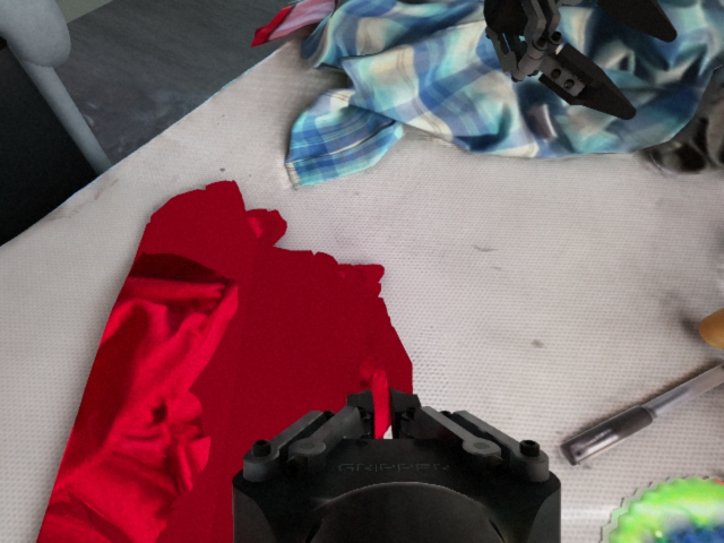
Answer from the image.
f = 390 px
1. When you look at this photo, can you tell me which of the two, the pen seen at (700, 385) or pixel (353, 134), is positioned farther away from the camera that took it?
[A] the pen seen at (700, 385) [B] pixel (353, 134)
B
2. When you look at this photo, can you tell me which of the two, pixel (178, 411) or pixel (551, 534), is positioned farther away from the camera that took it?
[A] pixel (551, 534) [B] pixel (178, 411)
B
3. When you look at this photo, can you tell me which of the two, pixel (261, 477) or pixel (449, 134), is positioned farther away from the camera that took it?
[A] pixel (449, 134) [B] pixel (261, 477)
A
